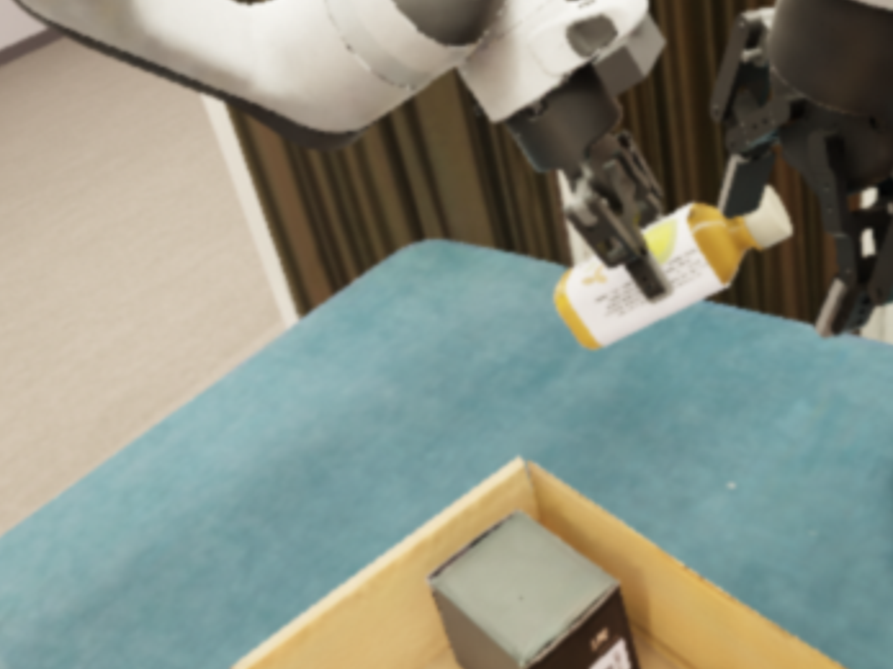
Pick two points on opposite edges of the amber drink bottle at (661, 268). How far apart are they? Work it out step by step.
Physical size ≈ 15.2 cm
Edges: (562, 318), (745, 227)
Size in the image = √((745 - 562)² + (318 - 227)²) = 204 px
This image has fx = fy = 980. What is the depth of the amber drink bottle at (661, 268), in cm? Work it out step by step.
Distance from the camera = focal length × physical size / size in the image = 980 × 15.2 / 204 = 73.0 cm
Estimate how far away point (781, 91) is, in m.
0.434
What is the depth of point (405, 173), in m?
1.468
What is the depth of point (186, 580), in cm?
87.8
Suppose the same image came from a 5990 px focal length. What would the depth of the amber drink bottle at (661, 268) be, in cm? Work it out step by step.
Distance from the camera = focal length × physical size / size in the image = 5990 × 15.2 / 204 = 446.3 cm
